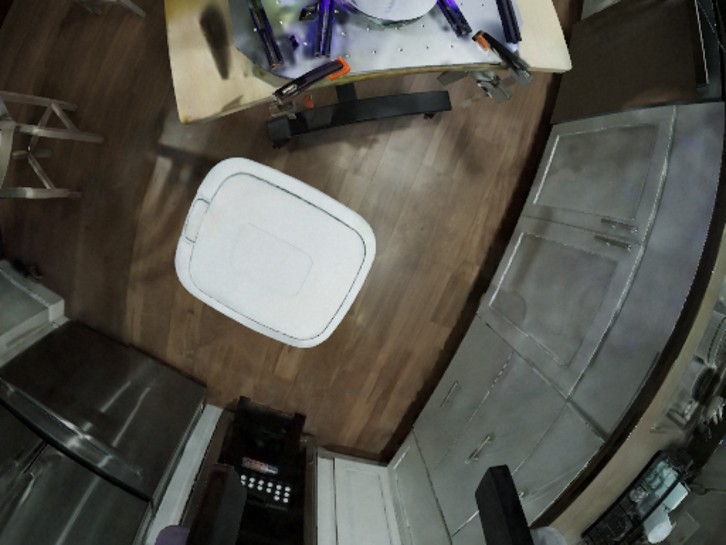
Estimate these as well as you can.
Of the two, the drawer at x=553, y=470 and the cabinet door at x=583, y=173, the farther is the cabinet door.
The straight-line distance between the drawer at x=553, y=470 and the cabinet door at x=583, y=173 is 87.3 centimetres.
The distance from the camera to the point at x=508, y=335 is 95.5 centimetres.
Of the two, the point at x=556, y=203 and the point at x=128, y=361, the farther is the point at x=128, y=361.
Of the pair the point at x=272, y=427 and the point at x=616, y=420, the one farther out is the point at x=272, y=427.
